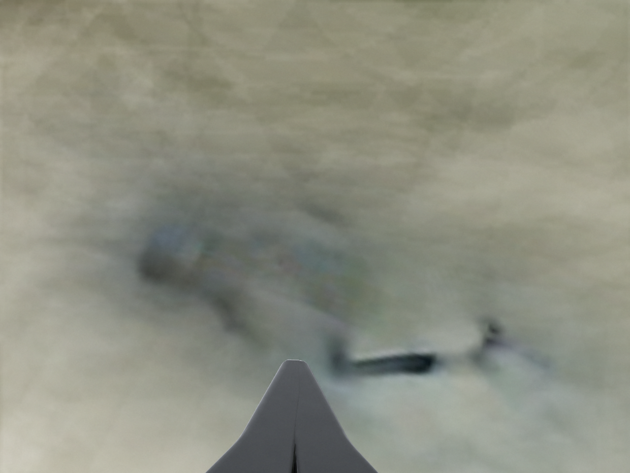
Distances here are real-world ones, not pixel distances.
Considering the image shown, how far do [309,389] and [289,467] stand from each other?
1.01 inches

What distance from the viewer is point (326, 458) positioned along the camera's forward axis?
0.246 ft

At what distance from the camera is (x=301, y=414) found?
0.288 ft

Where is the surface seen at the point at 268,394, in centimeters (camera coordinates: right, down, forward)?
(-0.7, 2.5, 9.5)

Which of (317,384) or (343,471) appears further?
(317,384)

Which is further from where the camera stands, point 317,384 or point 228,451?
point 317,384

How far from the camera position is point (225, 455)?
0.075 meters

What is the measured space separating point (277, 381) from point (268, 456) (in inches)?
1.02

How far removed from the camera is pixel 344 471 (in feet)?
0.237

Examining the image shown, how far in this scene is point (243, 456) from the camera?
74 millimetres

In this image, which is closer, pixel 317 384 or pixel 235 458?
pixel 235 458

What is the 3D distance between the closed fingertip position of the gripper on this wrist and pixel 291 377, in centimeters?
1.5

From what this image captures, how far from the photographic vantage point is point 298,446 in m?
0.078

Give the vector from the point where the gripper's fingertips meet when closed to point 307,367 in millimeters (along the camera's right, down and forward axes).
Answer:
(3, -5, -8)

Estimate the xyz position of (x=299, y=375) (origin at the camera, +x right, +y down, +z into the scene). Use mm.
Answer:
(-3, 24, 104)

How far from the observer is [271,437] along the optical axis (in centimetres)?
8.0

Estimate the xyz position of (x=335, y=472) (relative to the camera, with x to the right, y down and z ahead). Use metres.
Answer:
(0.003, 0.029, 0.072)

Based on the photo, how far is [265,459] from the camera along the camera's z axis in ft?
0.243

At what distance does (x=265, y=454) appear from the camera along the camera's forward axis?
0.075 m
